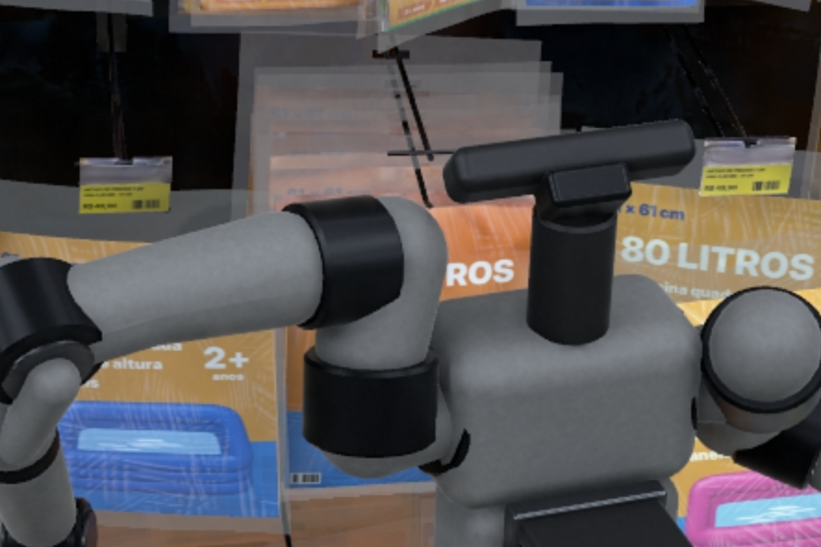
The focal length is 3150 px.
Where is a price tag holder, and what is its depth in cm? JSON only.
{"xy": [145, 177], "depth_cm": 268.3}
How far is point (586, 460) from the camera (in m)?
2.267
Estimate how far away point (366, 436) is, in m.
2.183
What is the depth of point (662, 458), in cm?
228.9
